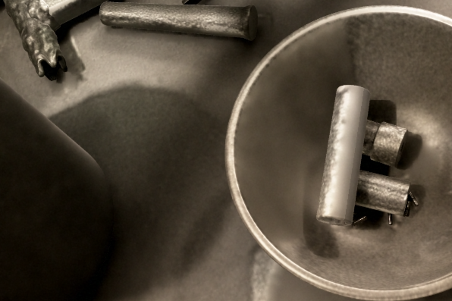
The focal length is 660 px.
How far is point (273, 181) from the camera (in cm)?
46.9
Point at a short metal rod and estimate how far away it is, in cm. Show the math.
Pixel: (239, 16)
Opposite edges: (100, 19), (257, 22)
Apparent span = √((257 - 100)² + (22 - 19)²) = 157 px
Actual span ≈ 13.4 cm
Distance from the camera = focal length × actual span / apparent span = 660 × 13.4 / 157 = 56.3 cm
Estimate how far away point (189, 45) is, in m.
0.552
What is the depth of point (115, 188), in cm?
51.4
